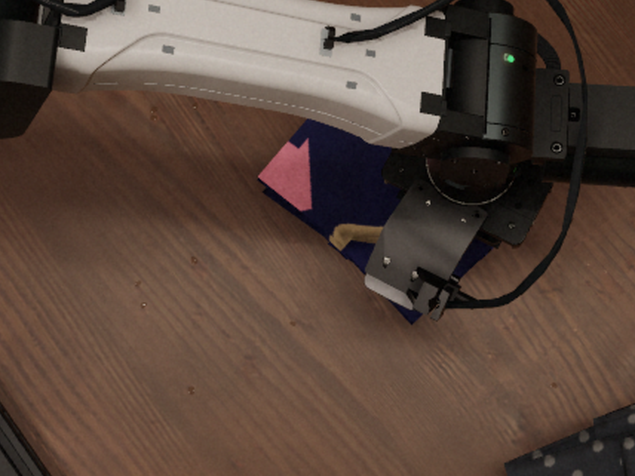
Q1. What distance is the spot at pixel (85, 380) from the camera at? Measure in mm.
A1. 833 millimeters

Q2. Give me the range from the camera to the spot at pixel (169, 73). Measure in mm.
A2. 505 millimeters

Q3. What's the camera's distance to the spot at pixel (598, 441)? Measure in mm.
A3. 793 millimeters

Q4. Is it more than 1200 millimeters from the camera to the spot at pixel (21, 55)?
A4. no

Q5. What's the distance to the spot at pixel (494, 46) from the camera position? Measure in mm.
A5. 555 millimeters

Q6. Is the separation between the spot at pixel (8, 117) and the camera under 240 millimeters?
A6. no

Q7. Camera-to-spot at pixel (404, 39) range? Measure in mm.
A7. 536 millimeters

